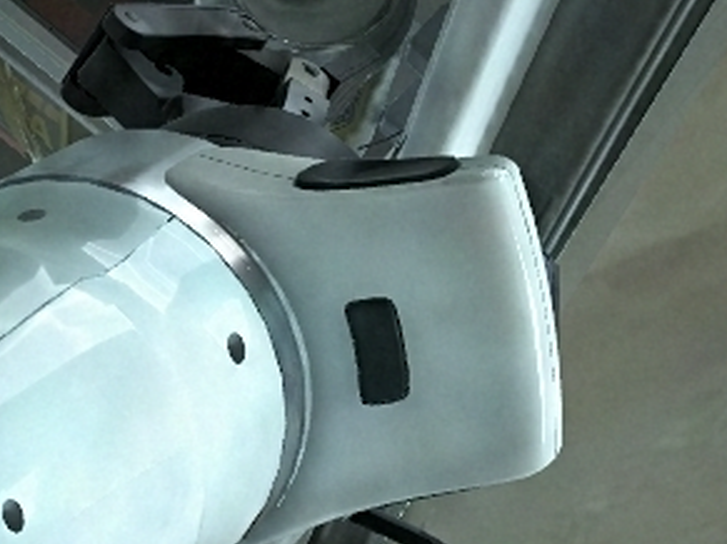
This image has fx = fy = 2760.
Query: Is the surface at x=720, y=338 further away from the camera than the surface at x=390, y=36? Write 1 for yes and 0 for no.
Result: 1
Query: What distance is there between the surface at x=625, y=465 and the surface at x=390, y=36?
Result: 1.25 m
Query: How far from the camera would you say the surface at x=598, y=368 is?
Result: 2.05 m
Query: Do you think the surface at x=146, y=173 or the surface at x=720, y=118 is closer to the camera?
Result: The surface at x=146, y=173
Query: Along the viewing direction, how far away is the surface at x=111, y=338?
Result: 0.48 m
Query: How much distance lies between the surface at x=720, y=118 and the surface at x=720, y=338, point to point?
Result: 0.18 m
